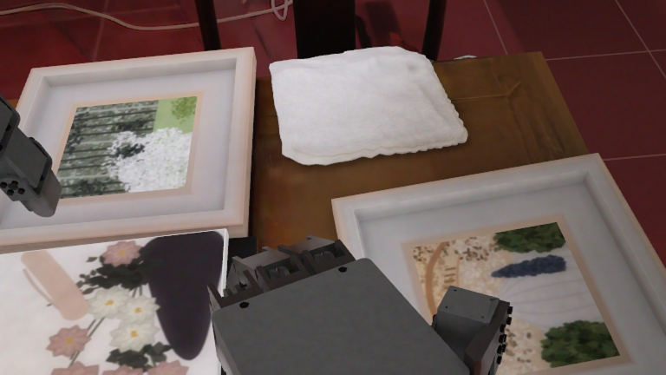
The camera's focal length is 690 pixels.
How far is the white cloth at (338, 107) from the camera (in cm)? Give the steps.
Physical span ≈ 18.5 cm
Edges: (277, 116), (444, 92)
Span in pixels = √((444 - 277)² + (116 - 92)²) = 169 px
Distance from the camera = focal length × physical span / span in pixels = 690 × 18.5 / 169 = 75.5 cm
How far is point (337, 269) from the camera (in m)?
0.385
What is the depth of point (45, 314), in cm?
56.3
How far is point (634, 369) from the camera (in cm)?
52.1
